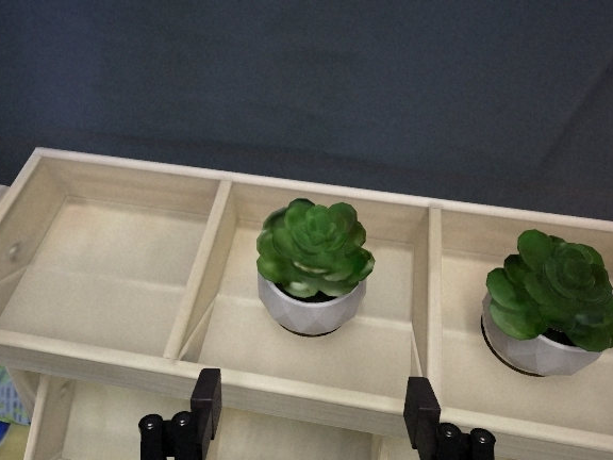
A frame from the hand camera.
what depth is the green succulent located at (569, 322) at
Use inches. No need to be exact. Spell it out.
Nine inches
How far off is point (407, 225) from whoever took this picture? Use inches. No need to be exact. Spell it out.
Twelve inches
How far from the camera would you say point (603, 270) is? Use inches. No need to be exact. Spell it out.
Nine inches
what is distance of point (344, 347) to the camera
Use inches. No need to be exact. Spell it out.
Eleven inches
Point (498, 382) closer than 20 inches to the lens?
Yes
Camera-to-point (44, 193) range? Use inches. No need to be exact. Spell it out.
Twelve inches
